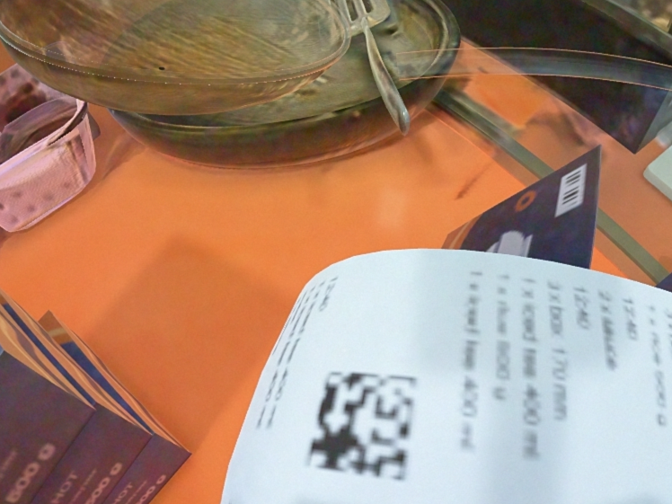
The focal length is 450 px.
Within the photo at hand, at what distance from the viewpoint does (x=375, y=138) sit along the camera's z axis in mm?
343

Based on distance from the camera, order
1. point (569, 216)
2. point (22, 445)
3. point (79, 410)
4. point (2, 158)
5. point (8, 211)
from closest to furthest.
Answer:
point (22, 445), point (79, 410), point (569, 216), point (8, 211), point (2, 158)

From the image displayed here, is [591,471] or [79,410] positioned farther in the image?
[79,410]

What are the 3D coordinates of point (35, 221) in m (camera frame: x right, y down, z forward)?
(-0.265, -0.032, 0.332)

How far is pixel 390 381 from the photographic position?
81mm

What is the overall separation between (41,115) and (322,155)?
0.31m

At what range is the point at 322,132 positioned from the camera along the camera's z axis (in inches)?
11.88

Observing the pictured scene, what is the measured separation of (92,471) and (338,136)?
0.26m

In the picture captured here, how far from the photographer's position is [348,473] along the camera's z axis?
0.07 m

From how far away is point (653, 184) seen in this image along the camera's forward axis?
331 mm

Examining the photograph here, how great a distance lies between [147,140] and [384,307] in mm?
304

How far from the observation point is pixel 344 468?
0.236 feet

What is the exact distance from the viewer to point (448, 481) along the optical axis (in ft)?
0.22

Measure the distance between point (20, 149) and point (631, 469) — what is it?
475mm

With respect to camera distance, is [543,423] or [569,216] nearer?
[543,423]

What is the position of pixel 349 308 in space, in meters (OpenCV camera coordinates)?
(0.003, 0.013, 0.099)

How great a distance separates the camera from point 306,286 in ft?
0.43
